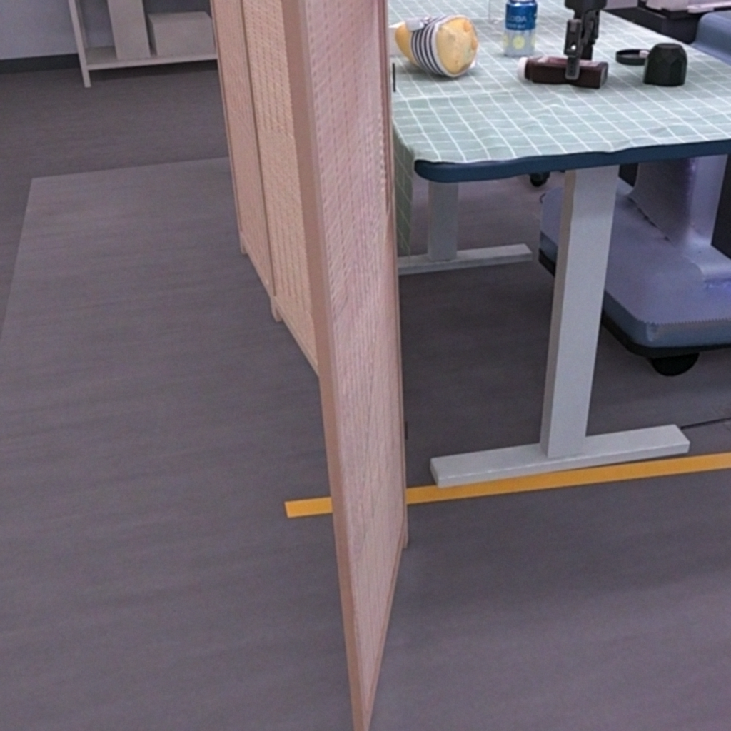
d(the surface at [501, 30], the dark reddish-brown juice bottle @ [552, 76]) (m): 0.51
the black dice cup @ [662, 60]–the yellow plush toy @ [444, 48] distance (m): 0.39
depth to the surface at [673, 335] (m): 2.04
